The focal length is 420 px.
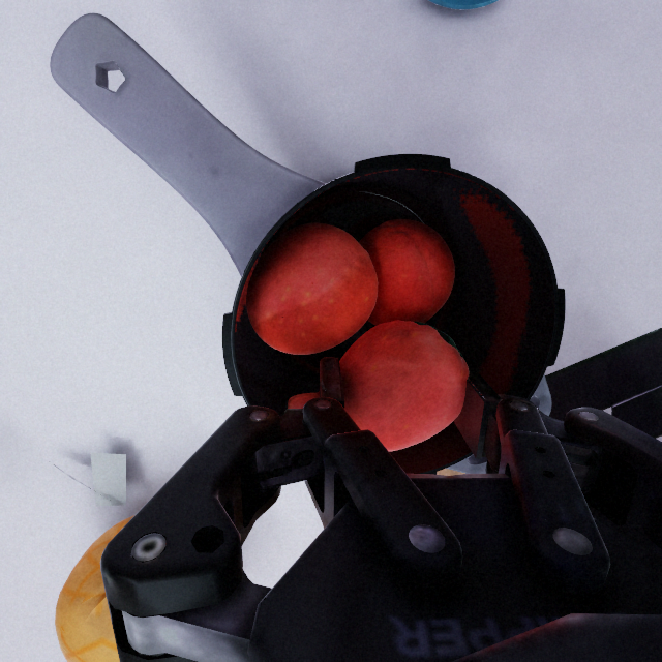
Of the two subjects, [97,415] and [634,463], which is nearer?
[634,463]

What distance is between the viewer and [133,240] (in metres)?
0.196

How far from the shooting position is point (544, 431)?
4.42 inches

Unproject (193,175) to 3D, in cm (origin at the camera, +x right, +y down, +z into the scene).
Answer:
(-4.0, -4.6, 12.4)

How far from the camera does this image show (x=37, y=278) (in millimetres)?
194

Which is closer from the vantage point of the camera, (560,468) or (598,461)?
(560,468)

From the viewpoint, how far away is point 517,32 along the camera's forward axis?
19.2 cm

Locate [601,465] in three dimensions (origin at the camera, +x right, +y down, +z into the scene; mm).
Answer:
(81, 40, 126)

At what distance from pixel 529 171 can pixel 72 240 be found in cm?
22.6

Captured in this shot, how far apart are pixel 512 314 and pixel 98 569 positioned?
223mm

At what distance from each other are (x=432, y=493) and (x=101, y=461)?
0.200 meters

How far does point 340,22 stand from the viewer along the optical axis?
177 mm

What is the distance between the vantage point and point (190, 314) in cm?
21.5

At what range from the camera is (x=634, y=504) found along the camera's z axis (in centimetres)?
10.7

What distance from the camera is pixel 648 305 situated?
271mm

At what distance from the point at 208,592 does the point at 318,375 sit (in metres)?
0.155

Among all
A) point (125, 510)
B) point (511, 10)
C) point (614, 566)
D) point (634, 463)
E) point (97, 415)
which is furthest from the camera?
point (125, 510)

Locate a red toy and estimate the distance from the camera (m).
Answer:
(290, 299), 0.142 m
